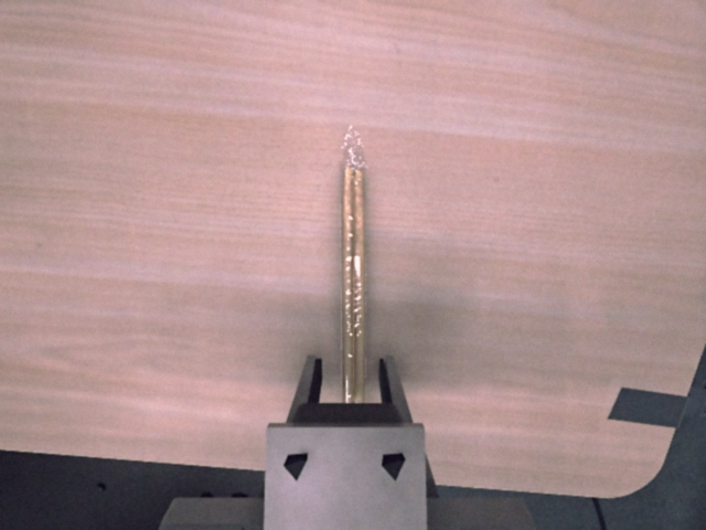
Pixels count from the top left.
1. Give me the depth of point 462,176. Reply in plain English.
Around 14.6 cm.
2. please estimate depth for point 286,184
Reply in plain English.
14.8 cm, roughly.
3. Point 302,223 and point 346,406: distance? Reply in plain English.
Close to 10.0 cm.
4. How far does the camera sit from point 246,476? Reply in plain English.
About 41.0 cm from the camera.
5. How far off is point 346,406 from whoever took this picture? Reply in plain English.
About 6.9 cm.
